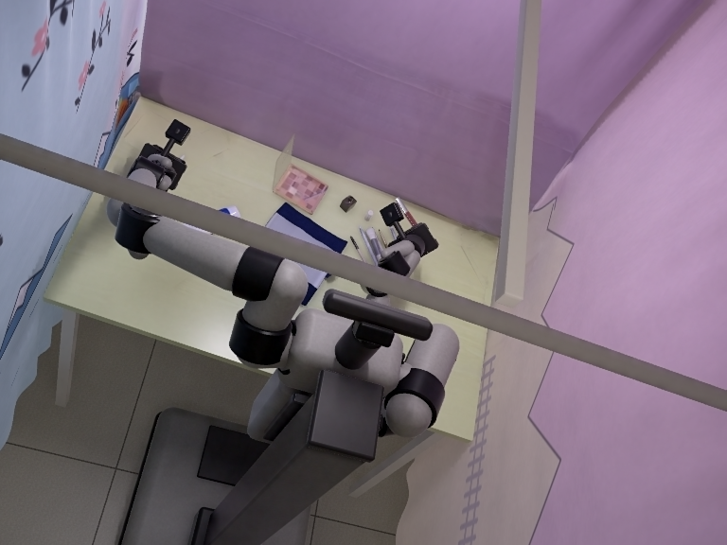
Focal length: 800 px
Input: I'd like the distance from the camera to point [386, 487]. Tell me briefly.
Output: In camera coordinates, point [386, 487] has a depth of 2.53 m.
Input: I'd like to know the distance between the pink eyeshadow palette at [306, 193] and point [400, 279]. Answer in a sentence.
Output: The actual distance between the pink eyeshadow palette at [306, 193] and point [400, 279] is close to 1.41 m.
Input: Please estimate how far point [386, 487] lies from point [364, 389]. Tell me briefly.
Output: From point [386, 487] to point [364, 389] it is 1.34 m.
Input: Measure how far point [18, 507] and point [36, 503] are from each other. Answer in a sentence.
Output: Measured in 3D, the distance from point [18, 507] to point [36, 503] is 0.04 m.
Input: For the log: distance between point [130, 173] and point [15, 494]? Answer in a sentence.
Output: A straight line from point [130, 173] to point [15, 494] would be 1.09 m long.
Input: Depth estimate for the pink eyeshadow palette at [306, 193], please. Answer in a sentence.
Output: The distance from the camera to the pink eyeshadow palette at [306, 193] is 2.02 m.
